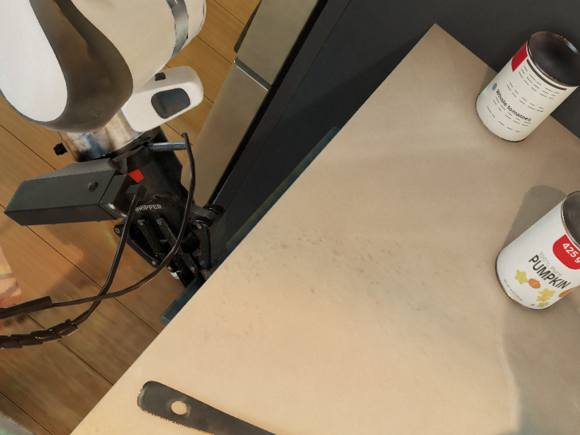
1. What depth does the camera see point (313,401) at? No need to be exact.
Looks like 67 cm.
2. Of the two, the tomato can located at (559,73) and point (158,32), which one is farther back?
I think the tomato can located at (559,73).
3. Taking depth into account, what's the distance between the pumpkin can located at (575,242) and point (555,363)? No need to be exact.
Best guess: 14 cm.
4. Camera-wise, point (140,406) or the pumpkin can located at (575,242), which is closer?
Closer: point (140,406)
